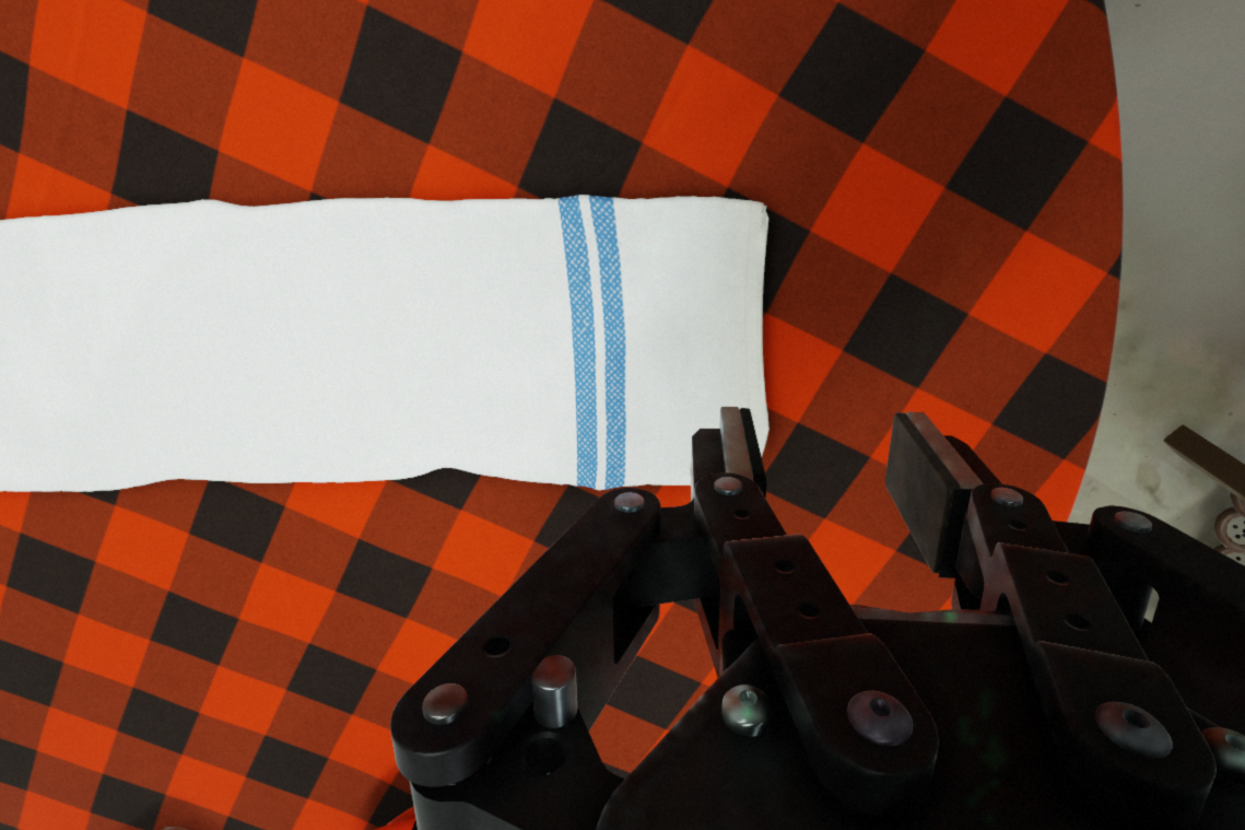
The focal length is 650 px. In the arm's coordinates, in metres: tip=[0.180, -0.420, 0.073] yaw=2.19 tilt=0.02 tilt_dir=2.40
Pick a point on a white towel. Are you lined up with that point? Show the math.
White towel: at (156, 374)
Where the gripper would land: (762, 313)
Gap right in the image: about -0.283 m
Gap up in the image: about -0.032 m
Image right, in the arm's axes = (cos(yaw), sin(yaw)) = (cos(2.19), sin(2.19)) = (-0.580, 0.814)
Image up, in the arm's axes = (-sin(yaw), cos(yaw)) = (-0.814, -0.580)
Move = gap right * image right + gap up * image up = -0.283 * (-0.580, 0.814) + (-0.032) * (-0.814, -0.580) = (0.190, -0.212) m
Target = tip + move = (0.180, -0.420) + (0.190, -0.212) = (0.370, -0.632) m
Distance to move = sqrt(0.190^2 + (-0.212)^2) = 0.285 m
Lined up (within 0.02 m)? 0.285 >= 0.02, so no
